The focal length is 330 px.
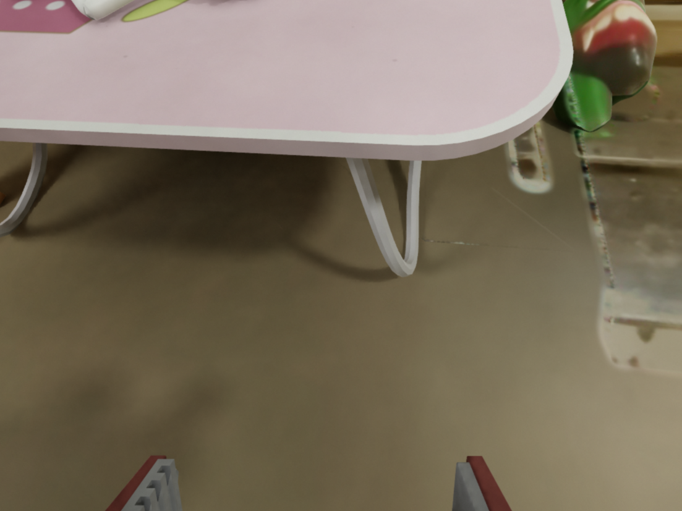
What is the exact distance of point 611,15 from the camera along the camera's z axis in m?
0.33

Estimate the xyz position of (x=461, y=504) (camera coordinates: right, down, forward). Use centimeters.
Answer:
(2.9, 5.9, 7.5)

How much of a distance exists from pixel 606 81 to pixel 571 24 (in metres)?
0.07

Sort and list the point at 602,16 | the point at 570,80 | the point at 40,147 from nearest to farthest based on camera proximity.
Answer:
1. the point at 602,16
2. the point at 570,80
3. the point at 40,147

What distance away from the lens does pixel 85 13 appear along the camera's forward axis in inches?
7.73

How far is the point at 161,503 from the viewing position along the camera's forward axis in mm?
76

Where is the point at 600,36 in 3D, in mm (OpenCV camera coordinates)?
(274, -230, 337)

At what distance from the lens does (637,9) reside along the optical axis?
1.058 ft

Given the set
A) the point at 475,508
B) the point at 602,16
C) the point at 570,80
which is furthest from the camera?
the point at 570,80

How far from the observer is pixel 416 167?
0.36m

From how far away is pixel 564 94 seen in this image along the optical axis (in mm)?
377

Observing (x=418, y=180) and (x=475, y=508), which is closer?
(x=475, y=508)

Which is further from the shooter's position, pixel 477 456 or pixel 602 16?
pixel 602 16

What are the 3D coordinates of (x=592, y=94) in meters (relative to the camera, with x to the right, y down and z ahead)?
(0.285, -0.181, 0.359)

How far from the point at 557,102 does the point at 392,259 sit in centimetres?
31.6

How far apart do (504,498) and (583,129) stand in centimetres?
46.6

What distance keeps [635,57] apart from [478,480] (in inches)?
18.32

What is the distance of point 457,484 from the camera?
3.07 inches

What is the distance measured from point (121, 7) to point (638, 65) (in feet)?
1.54

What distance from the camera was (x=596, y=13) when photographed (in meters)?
0.33

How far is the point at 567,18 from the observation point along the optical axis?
1.180 ft

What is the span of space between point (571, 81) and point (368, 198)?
1.065 ft
